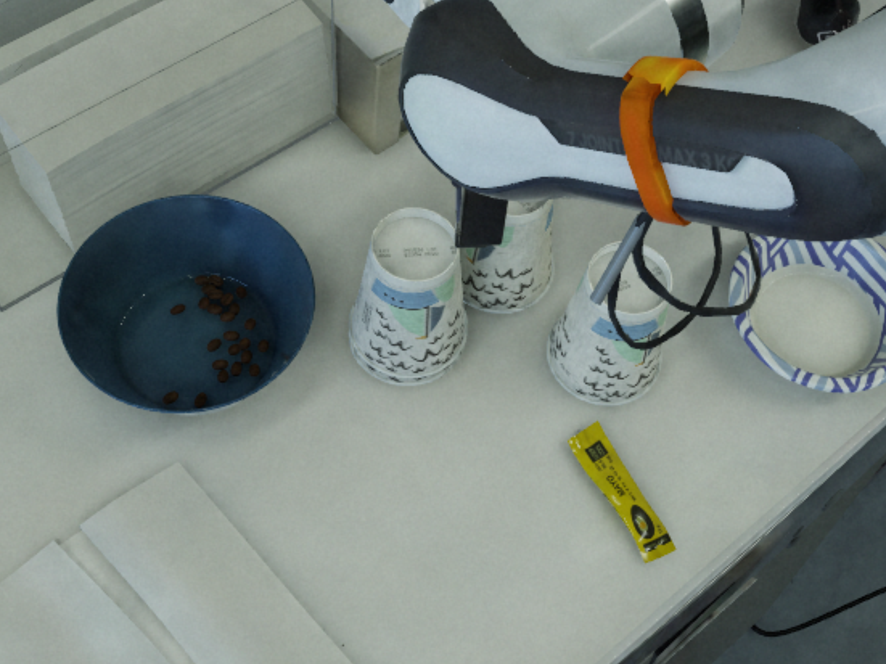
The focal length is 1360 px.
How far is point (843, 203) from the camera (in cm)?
49.7
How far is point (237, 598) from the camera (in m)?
0.901
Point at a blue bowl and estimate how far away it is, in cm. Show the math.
Pixel: (148, 341)
Opposite edges: (56, 304), (314, 304)
Span in the image = 314 − 56 = 258 px
Actual span ≈ 17.6 cm
Depth = focal length × actual span ÷ span in the image = 1360 × 17.6 ÷ 258 = 92.8 cm
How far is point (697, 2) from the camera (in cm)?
63.6
